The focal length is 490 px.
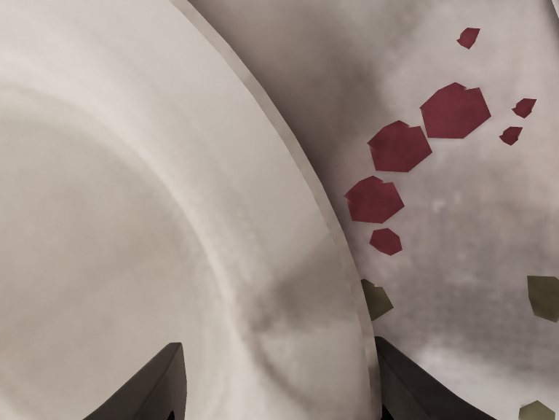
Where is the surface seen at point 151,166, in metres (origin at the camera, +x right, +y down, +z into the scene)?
(-0.032, -0.011, 0.123)

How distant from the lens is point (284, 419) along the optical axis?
4.56 inches

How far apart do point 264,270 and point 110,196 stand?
0.060 metres

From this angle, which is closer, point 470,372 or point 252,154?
point 252,154

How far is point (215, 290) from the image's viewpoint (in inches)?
5.19

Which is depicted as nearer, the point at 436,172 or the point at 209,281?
the point at 436,172

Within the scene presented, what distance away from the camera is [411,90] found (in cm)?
10.5

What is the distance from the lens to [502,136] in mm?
100

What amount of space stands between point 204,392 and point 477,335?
0.265 feet

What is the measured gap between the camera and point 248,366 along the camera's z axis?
12.3 cm

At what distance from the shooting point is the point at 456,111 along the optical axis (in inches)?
3.99

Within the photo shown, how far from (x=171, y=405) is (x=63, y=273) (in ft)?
0.259

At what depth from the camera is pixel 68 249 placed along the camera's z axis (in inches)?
6.01

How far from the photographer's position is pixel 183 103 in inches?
3.78

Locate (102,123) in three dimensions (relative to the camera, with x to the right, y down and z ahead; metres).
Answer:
(-0.045, -0.022, 0.126)

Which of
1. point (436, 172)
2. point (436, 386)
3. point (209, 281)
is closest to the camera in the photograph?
point (436, 386)

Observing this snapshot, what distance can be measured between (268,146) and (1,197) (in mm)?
109

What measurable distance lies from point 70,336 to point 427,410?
0.131 metres

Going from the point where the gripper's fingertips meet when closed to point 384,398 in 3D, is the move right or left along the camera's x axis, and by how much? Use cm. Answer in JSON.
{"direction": "right", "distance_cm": 2.1}

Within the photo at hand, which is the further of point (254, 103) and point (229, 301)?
point (229, 301)

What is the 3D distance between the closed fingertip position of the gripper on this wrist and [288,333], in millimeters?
12

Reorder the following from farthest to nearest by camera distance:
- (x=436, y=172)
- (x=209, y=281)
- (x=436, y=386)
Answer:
1. (x=209, y=281)
2. (x=436, y=172)
3. (x=436, y=386)

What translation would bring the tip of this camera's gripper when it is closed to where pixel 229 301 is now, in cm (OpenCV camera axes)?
(-1.2, -1.2, 0.9)

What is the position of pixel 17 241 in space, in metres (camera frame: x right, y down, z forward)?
(-0.085, 0.010, 0.160)

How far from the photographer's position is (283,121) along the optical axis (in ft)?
0.290

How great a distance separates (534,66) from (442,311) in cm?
5.8

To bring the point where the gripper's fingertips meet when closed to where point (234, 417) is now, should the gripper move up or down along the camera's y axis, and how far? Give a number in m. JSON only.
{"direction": "down", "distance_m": 0.023}
